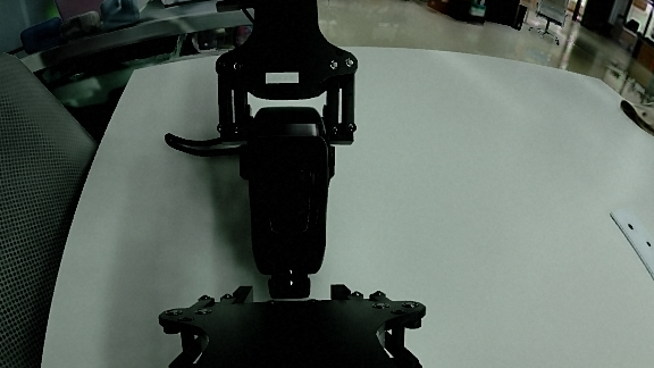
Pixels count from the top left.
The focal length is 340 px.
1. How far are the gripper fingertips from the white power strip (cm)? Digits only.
40.5
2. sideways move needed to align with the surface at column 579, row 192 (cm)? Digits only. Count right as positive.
34.3
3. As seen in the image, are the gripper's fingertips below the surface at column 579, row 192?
yes
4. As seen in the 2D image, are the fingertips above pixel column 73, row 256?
no
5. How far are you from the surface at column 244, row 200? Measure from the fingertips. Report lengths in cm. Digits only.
13.1
